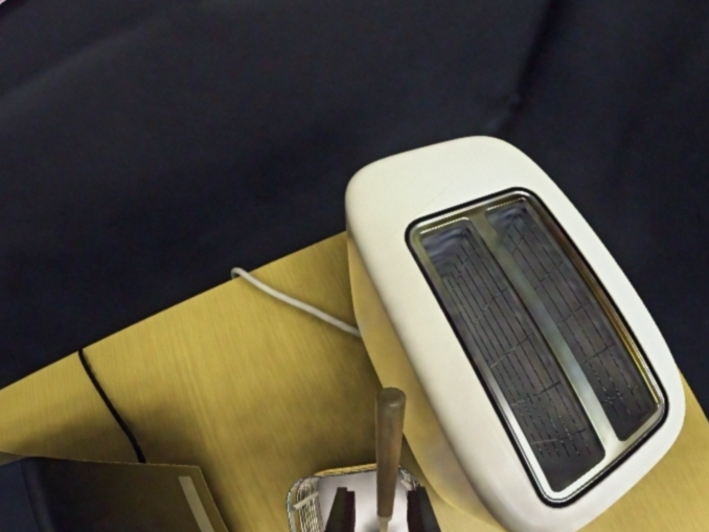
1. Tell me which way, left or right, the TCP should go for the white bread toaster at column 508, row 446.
Right
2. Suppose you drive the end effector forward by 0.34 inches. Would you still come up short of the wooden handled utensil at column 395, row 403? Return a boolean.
True
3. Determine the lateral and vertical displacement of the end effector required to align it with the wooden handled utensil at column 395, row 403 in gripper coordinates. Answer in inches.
0.2 inches to the right, then 1.5 inches up
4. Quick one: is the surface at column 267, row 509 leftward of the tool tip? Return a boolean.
True
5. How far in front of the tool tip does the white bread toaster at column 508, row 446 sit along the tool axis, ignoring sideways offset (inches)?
0.2 inches
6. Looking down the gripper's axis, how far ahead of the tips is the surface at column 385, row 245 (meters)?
0.048 meters
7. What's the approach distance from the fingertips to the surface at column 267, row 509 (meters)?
0.129 meters
